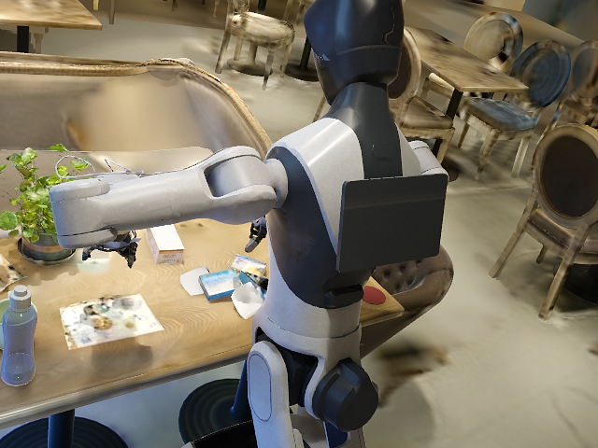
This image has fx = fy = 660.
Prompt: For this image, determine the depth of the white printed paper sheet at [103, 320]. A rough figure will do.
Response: approximately 1.7 m

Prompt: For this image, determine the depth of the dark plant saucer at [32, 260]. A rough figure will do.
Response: approximately 1.8 m

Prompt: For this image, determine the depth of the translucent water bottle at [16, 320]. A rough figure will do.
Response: approximately 1.3 m

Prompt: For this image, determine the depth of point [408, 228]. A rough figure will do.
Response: approximately 1.3 m

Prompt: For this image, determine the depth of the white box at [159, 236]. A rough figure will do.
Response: approximately 1.9 m

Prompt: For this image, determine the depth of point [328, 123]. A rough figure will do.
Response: approximately 1.3 m

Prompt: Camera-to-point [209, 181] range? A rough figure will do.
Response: approximately 1.2 m

